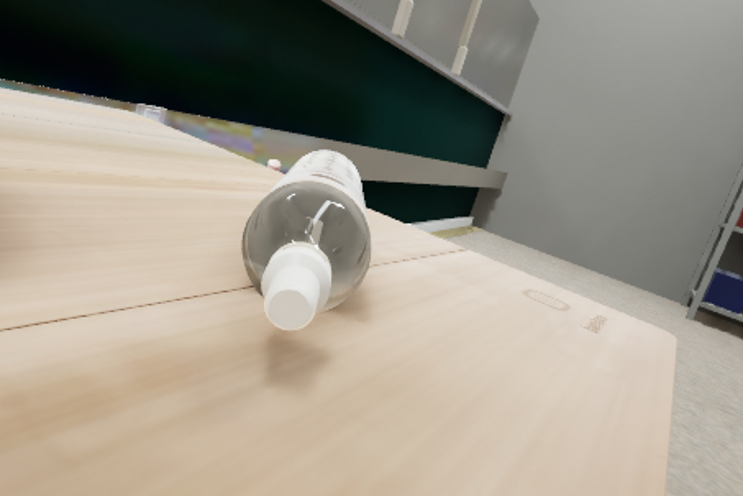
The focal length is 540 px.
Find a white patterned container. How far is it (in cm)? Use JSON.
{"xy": [327, 224], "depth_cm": 17.9}
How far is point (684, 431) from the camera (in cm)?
137.7
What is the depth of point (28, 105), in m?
0.479
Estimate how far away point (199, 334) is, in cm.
16.5
